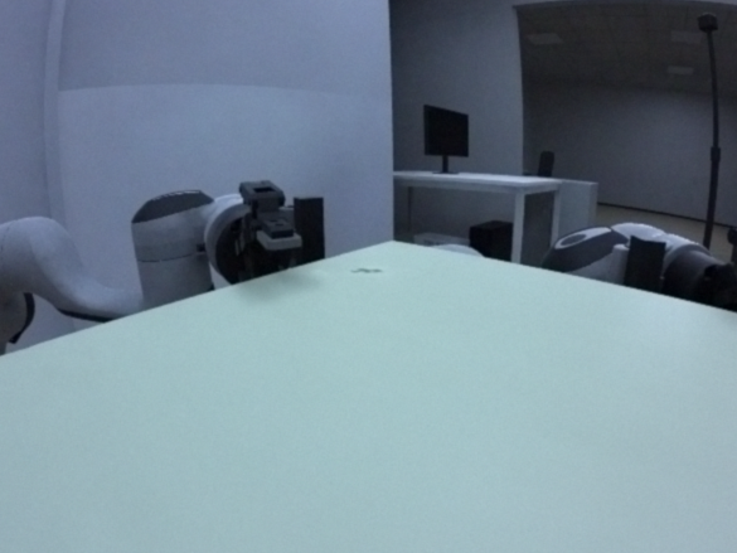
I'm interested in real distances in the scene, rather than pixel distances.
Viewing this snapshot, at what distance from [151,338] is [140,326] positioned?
0.063ft

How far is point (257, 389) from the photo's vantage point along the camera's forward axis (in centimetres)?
12.8

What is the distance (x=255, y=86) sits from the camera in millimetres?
1422

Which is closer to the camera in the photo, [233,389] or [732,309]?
[233,389]

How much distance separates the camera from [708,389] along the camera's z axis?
0.10m

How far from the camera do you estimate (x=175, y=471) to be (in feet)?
0.28

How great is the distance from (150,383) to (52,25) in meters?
1.48

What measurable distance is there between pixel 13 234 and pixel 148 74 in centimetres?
107.7

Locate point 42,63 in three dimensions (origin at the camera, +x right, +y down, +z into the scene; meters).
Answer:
(-1.110, -0.727, 0.766)

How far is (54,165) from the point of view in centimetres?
90.7

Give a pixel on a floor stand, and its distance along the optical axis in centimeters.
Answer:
(709, 223), 108.7 centimeters

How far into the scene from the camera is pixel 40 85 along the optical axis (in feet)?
2.59

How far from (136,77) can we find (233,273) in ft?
4.14

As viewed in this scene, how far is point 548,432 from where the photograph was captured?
3.99 inches

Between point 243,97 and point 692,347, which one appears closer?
point 692,347

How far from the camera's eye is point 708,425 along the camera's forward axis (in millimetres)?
86

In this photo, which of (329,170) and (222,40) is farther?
(329,170)

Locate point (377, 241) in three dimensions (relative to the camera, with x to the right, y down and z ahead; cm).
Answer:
(5.3, -21.0, 220.5)
